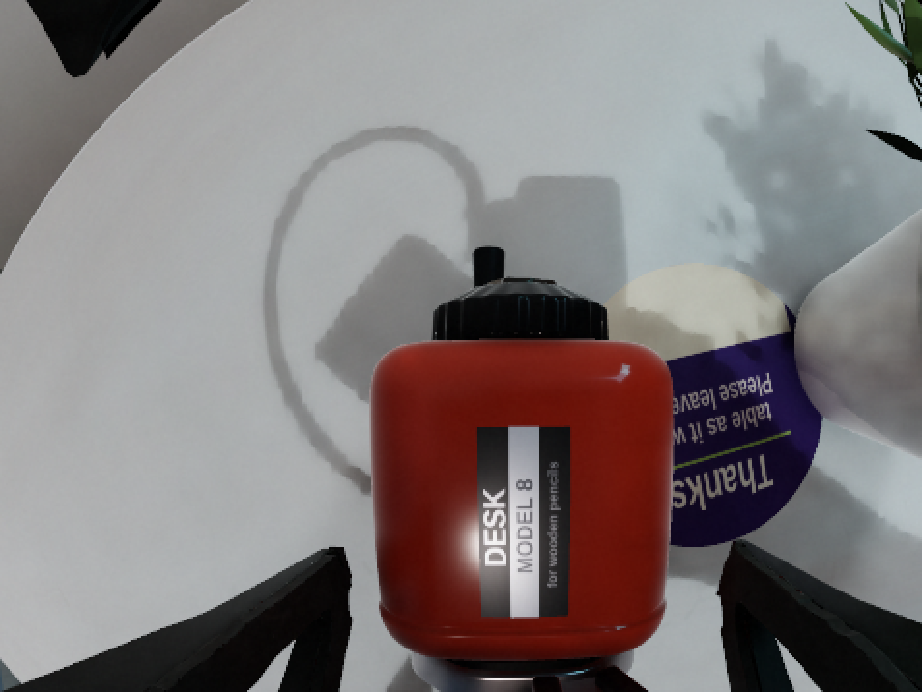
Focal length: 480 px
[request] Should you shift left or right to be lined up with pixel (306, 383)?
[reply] left
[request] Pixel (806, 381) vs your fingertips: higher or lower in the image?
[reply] higher
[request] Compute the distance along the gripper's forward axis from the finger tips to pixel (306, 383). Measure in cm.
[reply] 10.7 cm
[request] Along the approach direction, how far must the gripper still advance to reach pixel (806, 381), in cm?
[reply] 10.8 cm
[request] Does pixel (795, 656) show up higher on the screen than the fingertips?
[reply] no
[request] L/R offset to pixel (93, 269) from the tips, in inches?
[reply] left: 9.9 in
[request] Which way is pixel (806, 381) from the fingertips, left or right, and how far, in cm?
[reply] right: 12.3 cm
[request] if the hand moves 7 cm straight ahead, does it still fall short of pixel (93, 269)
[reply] yes
